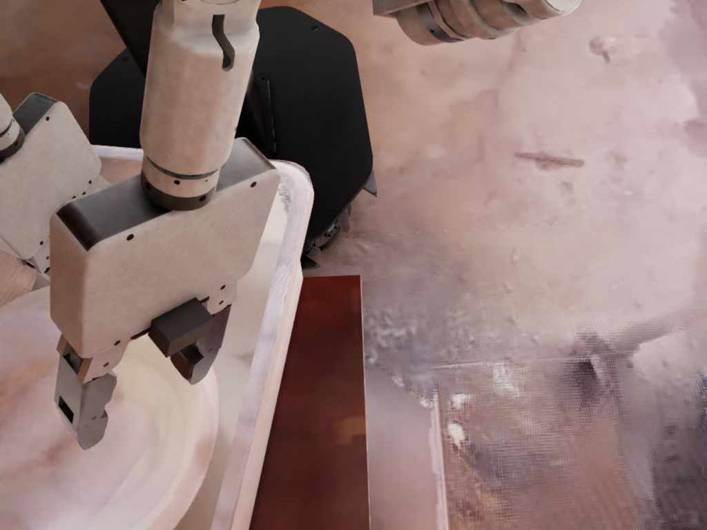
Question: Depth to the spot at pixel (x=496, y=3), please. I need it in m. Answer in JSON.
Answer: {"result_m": 0.57}

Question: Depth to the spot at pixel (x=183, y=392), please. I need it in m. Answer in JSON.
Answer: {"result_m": 0.86}

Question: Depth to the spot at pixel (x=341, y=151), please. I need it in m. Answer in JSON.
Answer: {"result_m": 1.29}

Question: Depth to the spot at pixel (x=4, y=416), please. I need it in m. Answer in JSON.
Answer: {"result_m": 0.89}

